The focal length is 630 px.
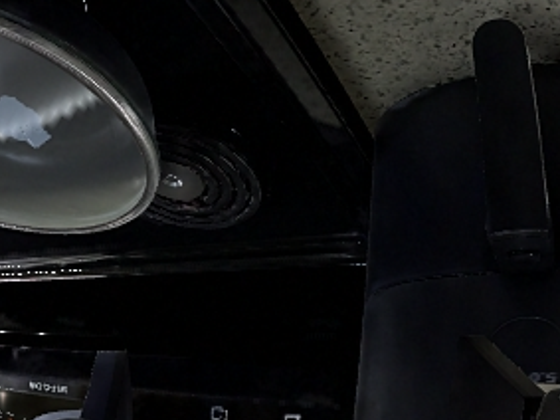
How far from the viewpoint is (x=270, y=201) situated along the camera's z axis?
1.793 feet

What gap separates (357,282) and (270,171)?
0.149m

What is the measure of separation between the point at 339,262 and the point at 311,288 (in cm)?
3.6

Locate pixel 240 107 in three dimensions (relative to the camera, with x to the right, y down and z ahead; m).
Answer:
(-0.027, -0.071, 0.436)

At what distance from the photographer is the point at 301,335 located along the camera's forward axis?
573 millimetres

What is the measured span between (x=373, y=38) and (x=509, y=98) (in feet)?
0.413

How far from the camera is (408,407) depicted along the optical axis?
0.349 meters

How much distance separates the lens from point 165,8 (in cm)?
35.8

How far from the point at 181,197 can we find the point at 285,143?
0.365 feet

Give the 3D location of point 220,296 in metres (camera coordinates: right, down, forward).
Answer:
(-0.060, 0.088, 0.638)

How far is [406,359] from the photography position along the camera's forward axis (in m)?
0.365

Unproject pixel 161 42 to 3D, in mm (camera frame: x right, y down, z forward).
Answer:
(-72, -106, 385)

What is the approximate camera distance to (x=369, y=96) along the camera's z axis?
1.584ft

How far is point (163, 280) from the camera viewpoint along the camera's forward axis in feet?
2.242

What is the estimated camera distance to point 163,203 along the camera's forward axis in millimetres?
536

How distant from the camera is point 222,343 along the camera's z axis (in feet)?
2.028
